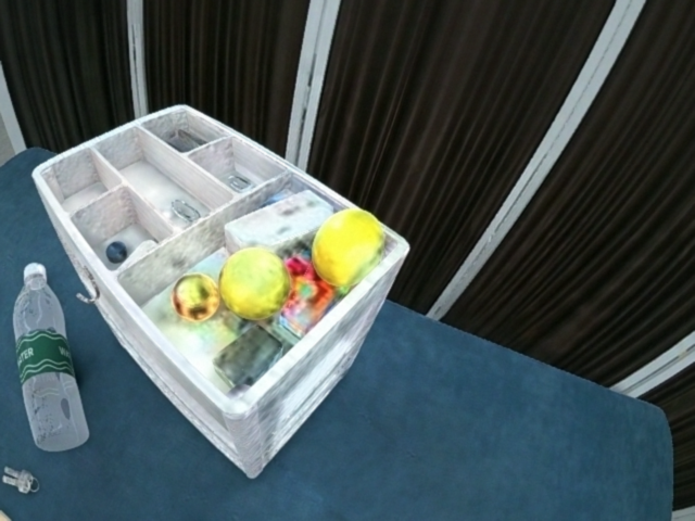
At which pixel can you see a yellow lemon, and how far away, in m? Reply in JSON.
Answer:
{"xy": [355, 249], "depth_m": 0.162}

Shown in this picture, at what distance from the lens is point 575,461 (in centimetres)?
35.9

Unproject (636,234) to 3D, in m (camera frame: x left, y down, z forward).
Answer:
(-0.622, -0.055, 0.596)

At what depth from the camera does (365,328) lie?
26.0cm

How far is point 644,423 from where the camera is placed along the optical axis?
408mm

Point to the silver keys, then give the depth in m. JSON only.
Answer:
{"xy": [22, 480], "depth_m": 0.212}

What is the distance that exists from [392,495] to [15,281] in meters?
0.549

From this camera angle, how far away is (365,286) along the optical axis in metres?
0.164

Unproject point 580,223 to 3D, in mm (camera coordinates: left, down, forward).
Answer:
(-538, -86, 706)

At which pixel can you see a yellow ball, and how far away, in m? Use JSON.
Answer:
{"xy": [244, 279], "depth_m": 0.152}

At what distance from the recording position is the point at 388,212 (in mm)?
970

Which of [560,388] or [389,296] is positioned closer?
[560,388]

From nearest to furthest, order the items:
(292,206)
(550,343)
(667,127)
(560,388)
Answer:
(292,206) < (560,388) < (667,127) < (550,343)

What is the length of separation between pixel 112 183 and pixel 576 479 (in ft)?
1.912

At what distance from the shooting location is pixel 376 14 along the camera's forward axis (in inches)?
23.37

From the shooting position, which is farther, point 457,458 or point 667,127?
point 667,127

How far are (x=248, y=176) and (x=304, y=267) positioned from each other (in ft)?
0.302

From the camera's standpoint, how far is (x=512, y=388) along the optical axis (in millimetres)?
417

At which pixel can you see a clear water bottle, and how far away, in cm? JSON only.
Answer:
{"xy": [68, 426], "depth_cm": 23.4}

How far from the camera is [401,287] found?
1191 mm

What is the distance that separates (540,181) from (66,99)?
1359 mm
